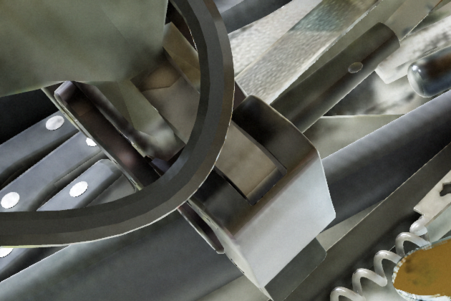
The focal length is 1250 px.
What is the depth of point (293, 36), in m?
0.48
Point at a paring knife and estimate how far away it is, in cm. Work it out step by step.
Pixel: (340, 67)
Endpoints: (349, 44), (371, 72)
Span in the image = sqrt((371 - 349)^2 + (72 - 44)^2) = 36 px
Physical span ≈ 1.4 cm
Distance = focal length * physical span / span in the image = 1250 * 1.4 / 36 = 48.6 cm
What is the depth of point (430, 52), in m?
0.47
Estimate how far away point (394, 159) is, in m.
0.44
